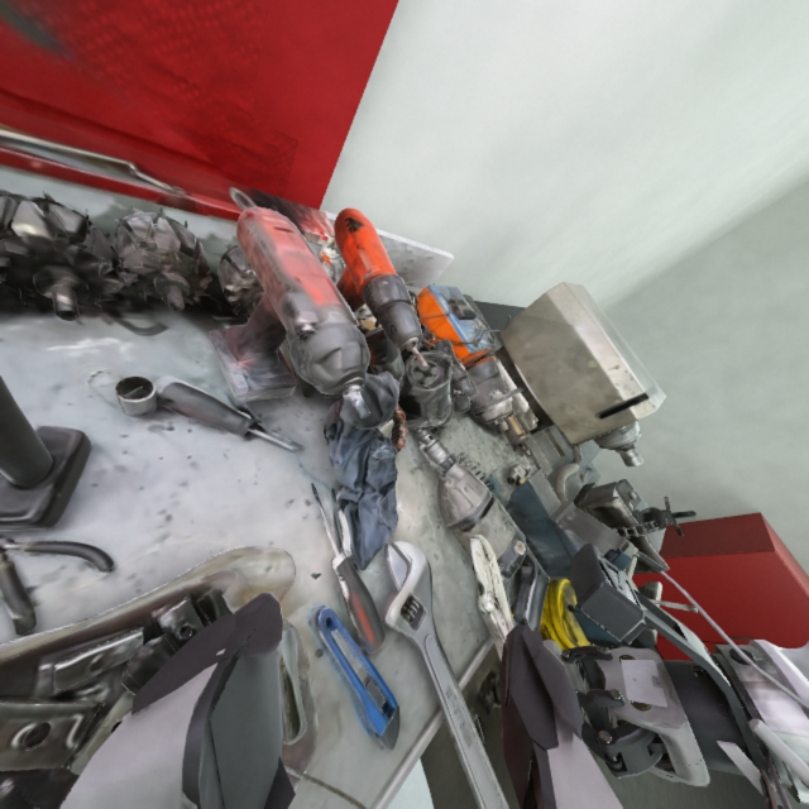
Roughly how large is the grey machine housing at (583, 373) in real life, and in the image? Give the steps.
True size ≈ 39.2 cm
Endpoints: (531, 304), (634, 442)
Apparent size = √((634 - 531)² + (442 - 304)²) = 172 px
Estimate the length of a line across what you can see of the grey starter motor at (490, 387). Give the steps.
True size ≈ 12.2 cm
Endpoints: (479, 417), (499, 366)
Apparent size = √((499 - 479)² + (417 - 366)²) = 55 px
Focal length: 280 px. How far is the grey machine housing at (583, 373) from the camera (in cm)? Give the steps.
Distance = focal length × true size / apparent size = 280 × 39.2 / 172 = 63.8 cm
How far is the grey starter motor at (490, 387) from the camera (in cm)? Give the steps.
Distance = focal length × true size / apparent size = 280 × 12.2 / 55 = 62.1 cm
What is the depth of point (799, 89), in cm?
80.1
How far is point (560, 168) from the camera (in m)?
0.664
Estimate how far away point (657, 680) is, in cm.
22.5
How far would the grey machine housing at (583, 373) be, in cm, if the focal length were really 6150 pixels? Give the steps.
Distance = focal length × true size / apparent size = 6150 × 39.2 / 172 = 1401.6 cm
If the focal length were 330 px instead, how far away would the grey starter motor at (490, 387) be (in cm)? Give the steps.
Distance = focal length × true size / apparent size = 330 × 12.2 / 55 = 73.2 cm
